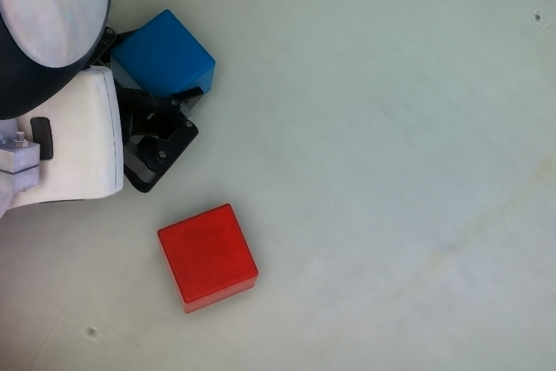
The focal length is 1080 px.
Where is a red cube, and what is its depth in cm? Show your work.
Location: (220, 266)
Endpoints: (169, 273), (246, 242)
Apparent size = sqrt((246 - 169)^2 + (273 - 242)^2) = 83 px
Physical size: about 5.3 cm
Distance = focal length * physical size / apparent size = 1080 * 5.3 / 83 = 69.0 cm
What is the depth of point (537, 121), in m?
0.778
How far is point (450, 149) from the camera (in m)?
0.765
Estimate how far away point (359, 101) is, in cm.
76.8
